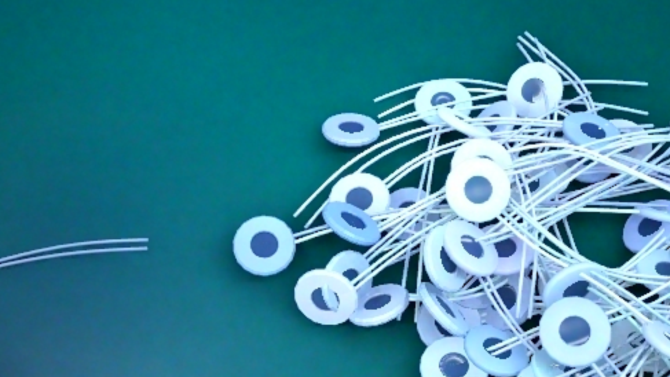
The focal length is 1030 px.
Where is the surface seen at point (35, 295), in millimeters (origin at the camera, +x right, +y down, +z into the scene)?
(-90, 32, 307)

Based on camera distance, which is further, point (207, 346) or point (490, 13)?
point (490, 13)

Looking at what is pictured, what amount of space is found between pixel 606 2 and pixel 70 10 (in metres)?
0.189

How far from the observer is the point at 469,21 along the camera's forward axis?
13.94 inches

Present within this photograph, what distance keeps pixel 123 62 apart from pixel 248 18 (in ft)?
0.152

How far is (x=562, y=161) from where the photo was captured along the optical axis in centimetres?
29.7

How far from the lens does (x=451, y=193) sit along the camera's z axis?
0.288 meters

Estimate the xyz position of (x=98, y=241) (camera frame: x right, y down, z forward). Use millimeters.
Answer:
(-72, 16, 314)

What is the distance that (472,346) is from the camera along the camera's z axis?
0.280 metres

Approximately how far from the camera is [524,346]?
284 mm

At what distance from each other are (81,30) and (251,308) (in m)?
0.127

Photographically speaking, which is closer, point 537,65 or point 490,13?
point 537,65

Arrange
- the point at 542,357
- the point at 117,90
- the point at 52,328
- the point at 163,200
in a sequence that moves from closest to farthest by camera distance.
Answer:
the point at 542,357, the point at 52,328, the point at 163,200, the point at 117,90

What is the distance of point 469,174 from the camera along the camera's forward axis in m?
0.289

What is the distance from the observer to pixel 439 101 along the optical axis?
1.083 ft

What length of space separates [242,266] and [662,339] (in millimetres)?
116

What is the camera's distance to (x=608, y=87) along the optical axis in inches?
13.23

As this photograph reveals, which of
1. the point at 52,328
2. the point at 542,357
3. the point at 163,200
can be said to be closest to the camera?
the point at 542,357

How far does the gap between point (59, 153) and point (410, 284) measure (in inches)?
4.84

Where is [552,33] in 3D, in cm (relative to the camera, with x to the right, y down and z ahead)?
(7.3, -5.2, 34.9)

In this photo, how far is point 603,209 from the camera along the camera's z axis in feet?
0.977

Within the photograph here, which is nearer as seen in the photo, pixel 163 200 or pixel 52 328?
pixel 52 328

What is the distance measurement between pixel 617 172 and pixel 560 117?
3.0 cm
